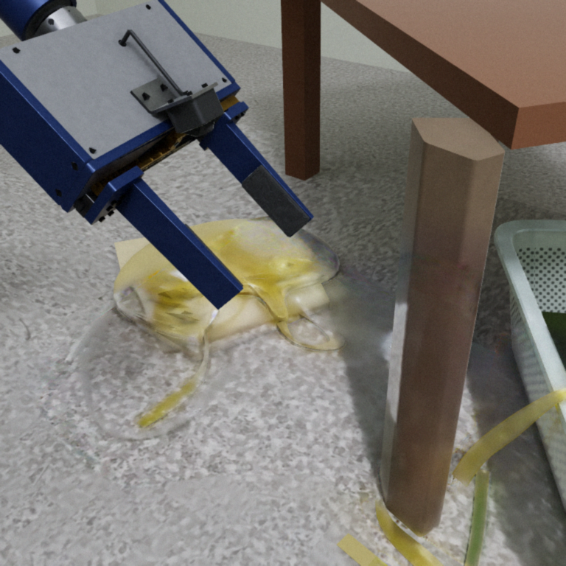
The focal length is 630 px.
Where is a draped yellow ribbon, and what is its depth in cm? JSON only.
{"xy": [465, 473], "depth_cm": 60.6}
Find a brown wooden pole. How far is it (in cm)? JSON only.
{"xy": [444, 323], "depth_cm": 50.5}
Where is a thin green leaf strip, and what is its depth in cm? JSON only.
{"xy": [476, 552], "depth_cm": 62.0}
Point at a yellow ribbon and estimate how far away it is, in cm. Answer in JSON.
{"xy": [408, 550], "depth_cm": 62.5}
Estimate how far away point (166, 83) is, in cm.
40.3
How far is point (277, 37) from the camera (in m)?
2.13
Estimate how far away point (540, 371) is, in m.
0.70
